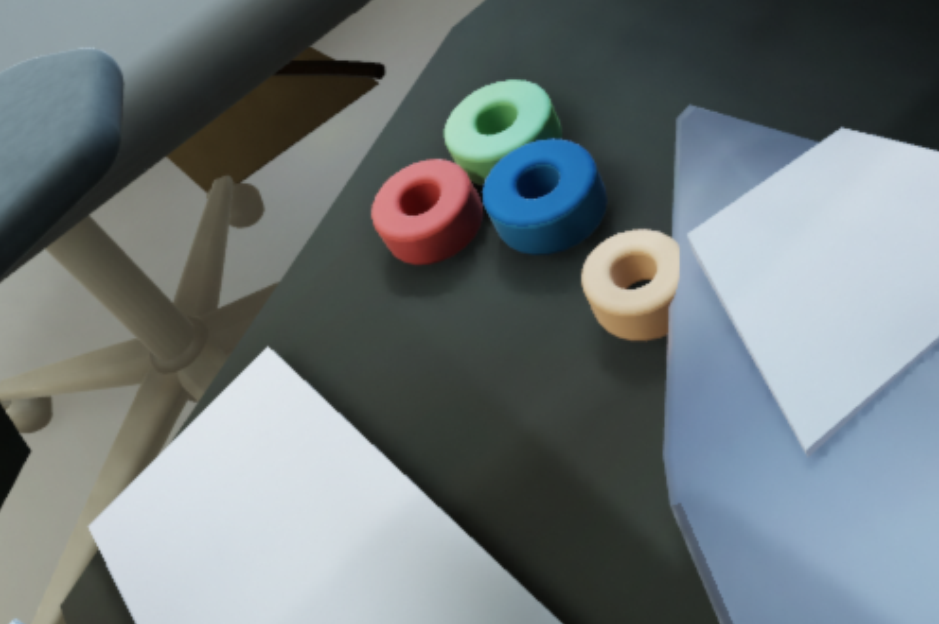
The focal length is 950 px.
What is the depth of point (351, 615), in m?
0.232
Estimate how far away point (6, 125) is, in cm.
40.1
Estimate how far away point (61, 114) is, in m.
0.388
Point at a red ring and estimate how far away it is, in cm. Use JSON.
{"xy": [425, 203], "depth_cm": 32.2}
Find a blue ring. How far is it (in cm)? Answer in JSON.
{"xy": [565, 191], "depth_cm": 28.1}
